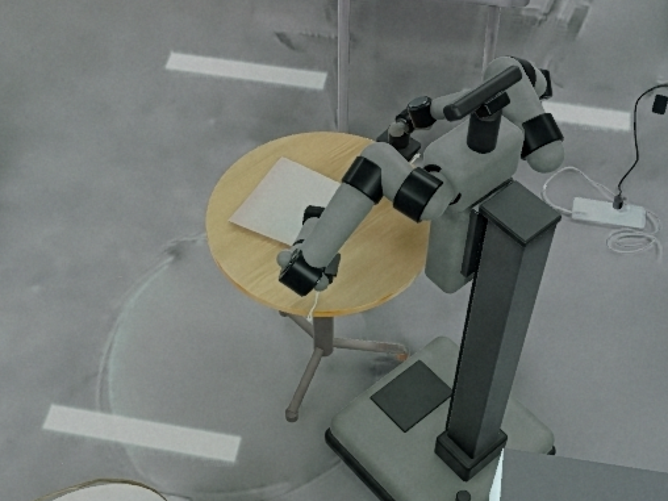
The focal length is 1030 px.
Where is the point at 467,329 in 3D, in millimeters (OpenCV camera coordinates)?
(309, 183, 2392)

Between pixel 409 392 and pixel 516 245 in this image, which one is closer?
pixel 516 245

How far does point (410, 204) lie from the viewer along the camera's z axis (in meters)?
1.988

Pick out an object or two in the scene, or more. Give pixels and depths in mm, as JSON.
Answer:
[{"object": "white power strip", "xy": [629, 220], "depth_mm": 3616}]

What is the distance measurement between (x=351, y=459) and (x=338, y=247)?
1.103m

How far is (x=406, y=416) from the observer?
292.9cm

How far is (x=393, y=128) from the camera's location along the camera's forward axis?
2602 millimetres

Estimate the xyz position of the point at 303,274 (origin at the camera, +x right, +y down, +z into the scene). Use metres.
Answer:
(-0.061, 0.046, 2.022)

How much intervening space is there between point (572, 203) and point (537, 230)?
170.6cm

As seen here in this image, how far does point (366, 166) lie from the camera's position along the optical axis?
2.006 metres

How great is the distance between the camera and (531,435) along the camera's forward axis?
9.515ft

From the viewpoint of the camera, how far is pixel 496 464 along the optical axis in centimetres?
284.5

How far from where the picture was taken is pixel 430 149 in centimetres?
204.0

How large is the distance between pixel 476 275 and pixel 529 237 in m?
0.250

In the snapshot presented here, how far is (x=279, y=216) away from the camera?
2688 mm

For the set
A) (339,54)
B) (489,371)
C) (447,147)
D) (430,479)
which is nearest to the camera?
(447,147)

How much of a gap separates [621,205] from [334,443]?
1.368 m

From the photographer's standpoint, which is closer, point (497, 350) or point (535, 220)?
point (535, 220)
